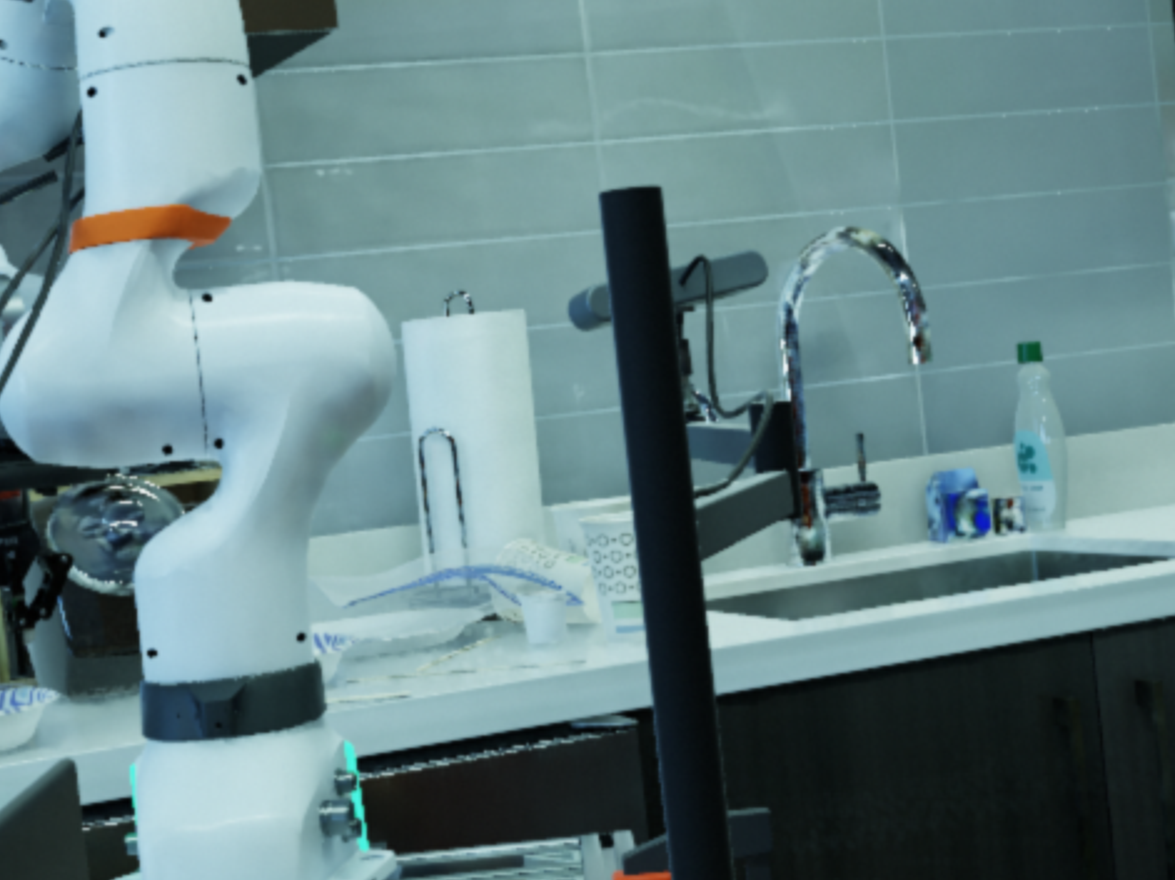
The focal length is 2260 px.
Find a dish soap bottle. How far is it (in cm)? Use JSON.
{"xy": [1039, 435], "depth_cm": 272.3}
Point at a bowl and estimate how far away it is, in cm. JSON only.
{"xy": [3, 721], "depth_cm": 180.6}
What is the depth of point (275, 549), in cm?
143.1
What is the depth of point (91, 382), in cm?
140.2
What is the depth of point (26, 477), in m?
1.79
